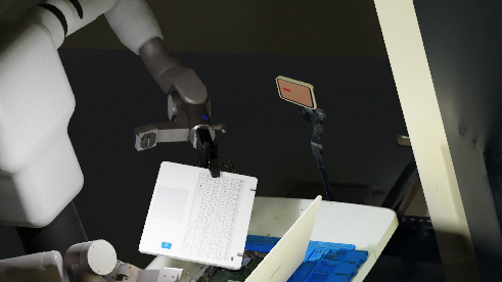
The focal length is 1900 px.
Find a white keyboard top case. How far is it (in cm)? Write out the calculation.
Location: (192, 198)
Edge pixels: (150, 206), (248, 224)
Apparent span = √((248 - 150)² + (224 - 206)²) = 100 px
Actual span ≈ 19.8 cm
Depth = focal length × actual span / apparent span = 1900 × 19.8 / 100 = 376.2 cm
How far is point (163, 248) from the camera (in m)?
3.67
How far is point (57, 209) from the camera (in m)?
3.82
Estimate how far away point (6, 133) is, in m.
3.64
